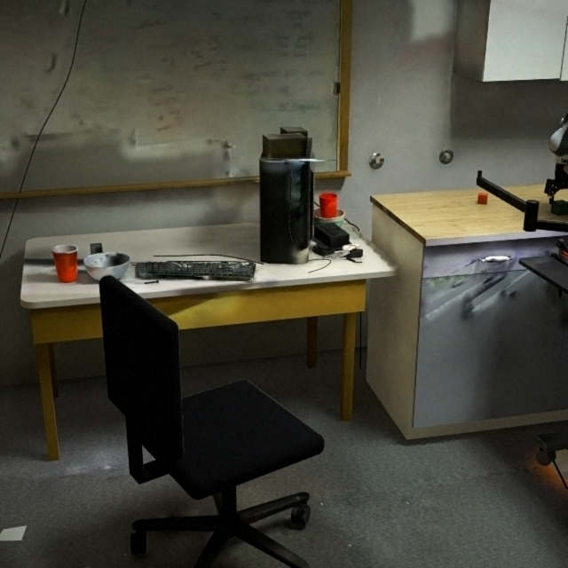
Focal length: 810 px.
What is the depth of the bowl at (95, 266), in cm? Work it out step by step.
True size ≈ 16.2 cm
Edges: (85, 267), (129, 263)
Size in the image = √((129 − 85)² + (267 − 263)²) = 44 px
Depth = focal length × true size / size in the image = 810 × 16.2 / 44 = 298.2 cm
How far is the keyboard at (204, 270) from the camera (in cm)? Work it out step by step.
True size ≈ 45.2 cm
Edges: (137, 269), (254, 272)
Size in the image = √((254 − 137)² + (272 − 269)²) = 117 px
Depth = focal length × true size / size in the image = 810 × 45.2 / 117 = 312.9 cm
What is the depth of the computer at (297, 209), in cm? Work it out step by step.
True size ≈ 42.8 cm
Edges: (297, 156), (297, 264)
Size in the image = 264 − 156 = 108 px
Depth = focal length × true size / size in the image = 810 × 42.8 / 108 = 321.0 cm
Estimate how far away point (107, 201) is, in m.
3.611
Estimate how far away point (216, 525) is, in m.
2.675
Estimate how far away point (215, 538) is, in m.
2.610
